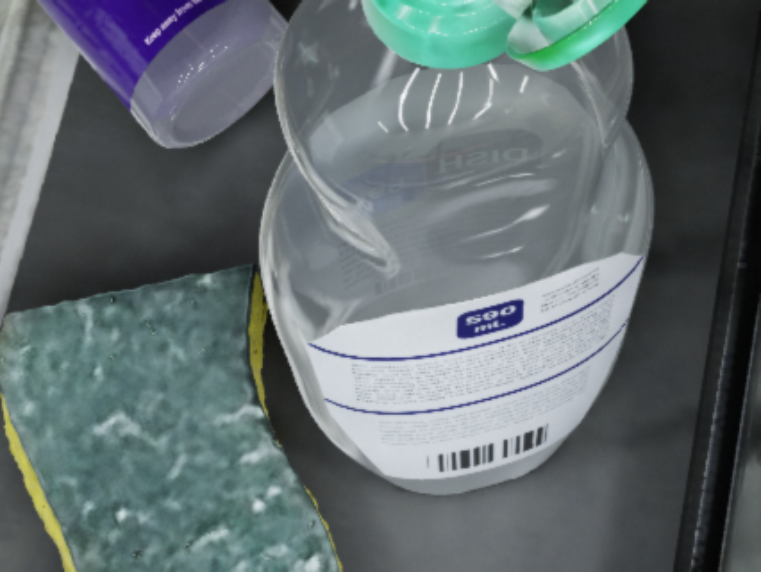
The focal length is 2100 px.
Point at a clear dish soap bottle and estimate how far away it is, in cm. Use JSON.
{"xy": [451, 170], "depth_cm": 36.4}
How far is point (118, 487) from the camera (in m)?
0.519
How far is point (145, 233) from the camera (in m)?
0.572
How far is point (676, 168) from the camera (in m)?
0.568
